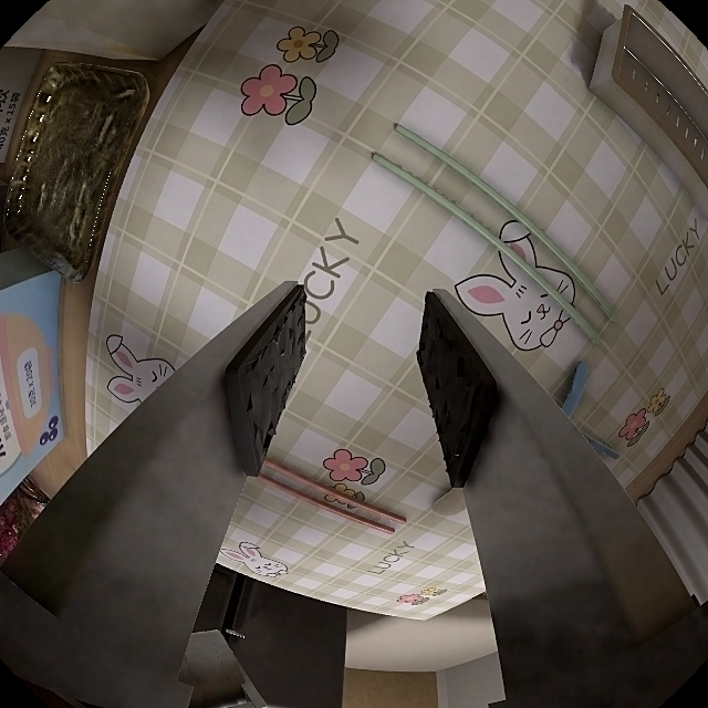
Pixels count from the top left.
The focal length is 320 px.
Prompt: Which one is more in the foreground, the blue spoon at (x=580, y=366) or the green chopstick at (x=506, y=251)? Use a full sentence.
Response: From the camera's viewpoint, the closer of the blue spoon at (x=580, y=366) and the green chopstick at (x=506, y=251) is the green chopstick.

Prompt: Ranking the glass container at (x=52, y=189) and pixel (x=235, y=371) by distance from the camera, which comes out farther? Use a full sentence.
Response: Checking the glass container at (x=52, y=189) against pixel (x=235, y=371), the farther from the camera turns out to be the glass container at (x=52, y=189).

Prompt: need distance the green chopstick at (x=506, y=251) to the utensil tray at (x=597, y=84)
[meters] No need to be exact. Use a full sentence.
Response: The utensil tray at (x=597, y=84) lies at a distance from the green chopstick at (x=506, y=251) of about 0.16 m.

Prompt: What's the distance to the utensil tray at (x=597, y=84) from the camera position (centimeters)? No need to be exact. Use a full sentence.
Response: From the lens, the utensil tray at (x=597, y=84) is about 12 cm away.

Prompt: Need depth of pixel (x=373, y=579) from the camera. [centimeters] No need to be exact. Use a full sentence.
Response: The camera sees pixel (x=373, y=579) at a depth of 38 cm.

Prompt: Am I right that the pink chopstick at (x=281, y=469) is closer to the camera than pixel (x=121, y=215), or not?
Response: no

